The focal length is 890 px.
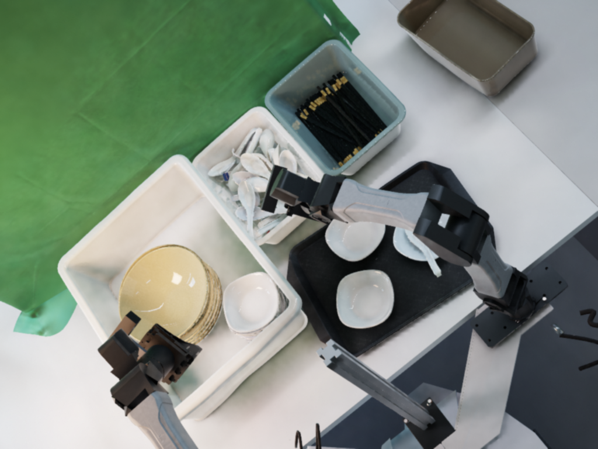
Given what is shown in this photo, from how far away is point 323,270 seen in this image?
1.976m

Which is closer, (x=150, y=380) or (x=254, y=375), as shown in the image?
(x=150, y=380)

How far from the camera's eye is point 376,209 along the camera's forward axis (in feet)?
4.894

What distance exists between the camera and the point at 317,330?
1.893 metres

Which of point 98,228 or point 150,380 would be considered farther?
point 98,228

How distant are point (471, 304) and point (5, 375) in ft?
3.839

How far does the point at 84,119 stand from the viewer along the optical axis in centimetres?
188.7

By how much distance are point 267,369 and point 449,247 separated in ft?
2.170

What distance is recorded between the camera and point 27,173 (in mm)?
1910

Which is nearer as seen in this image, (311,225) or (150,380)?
(150,380)

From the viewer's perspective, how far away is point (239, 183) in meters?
2.051

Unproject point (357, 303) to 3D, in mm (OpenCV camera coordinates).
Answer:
(125, 170, 1909)

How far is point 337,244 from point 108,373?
0.629 m

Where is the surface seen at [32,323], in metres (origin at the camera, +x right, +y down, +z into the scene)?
(-0.668, 0.246, 2.229)

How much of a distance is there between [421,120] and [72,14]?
31.63 inches

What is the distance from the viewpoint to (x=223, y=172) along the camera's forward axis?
210.9 cm

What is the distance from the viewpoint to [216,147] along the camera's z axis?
6.926 feet
